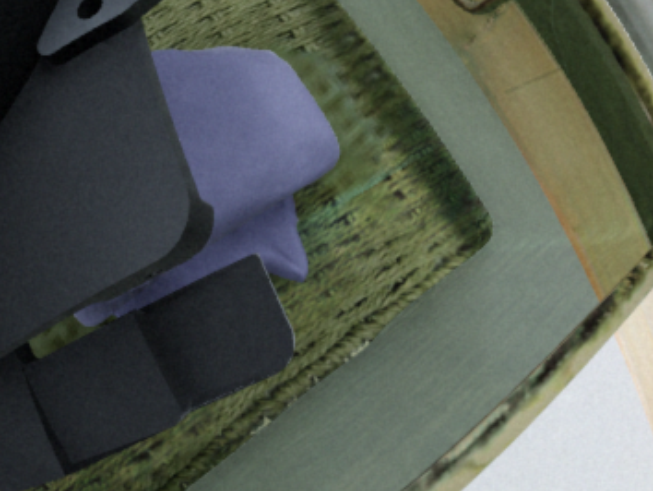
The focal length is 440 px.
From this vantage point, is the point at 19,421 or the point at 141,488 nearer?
the point at 19,421

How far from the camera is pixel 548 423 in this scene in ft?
0.678

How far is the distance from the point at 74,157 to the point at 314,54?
0.171 metres

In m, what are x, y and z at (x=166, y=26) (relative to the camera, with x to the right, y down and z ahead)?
(-0.076, -0.102, 0.178)

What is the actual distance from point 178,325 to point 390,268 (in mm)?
130

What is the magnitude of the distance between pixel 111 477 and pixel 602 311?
7.37 inches

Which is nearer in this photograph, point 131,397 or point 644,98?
point 131,397

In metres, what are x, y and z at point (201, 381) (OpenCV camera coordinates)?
(-0.022, 0.023, 0.072)

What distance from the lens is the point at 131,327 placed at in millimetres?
65

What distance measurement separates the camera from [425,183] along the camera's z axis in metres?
0.199

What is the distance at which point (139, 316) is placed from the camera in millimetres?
67

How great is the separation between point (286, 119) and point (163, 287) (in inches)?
2.90

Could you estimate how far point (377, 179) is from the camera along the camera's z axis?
194mm

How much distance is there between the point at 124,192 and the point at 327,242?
0.143m

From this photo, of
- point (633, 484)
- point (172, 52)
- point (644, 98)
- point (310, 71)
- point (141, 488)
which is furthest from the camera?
point (633, 484)

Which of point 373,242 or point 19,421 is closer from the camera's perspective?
point 19,421

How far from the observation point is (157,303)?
0.235 feet

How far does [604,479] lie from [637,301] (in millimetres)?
223

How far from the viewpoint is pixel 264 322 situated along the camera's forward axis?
0.238 feet

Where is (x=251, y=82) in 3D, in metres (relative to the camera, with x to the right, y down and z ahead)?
(-0.025, -0.053, 0.133)

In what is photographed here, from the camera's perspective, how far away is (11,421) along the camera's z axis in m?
0.059

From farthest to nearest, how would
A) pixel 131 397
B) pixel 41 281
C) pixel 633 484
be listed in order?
1. pixel 633 484
2. pixel 131 397
3. pixel 41 281

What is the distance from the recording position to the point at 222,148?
0.126 metres
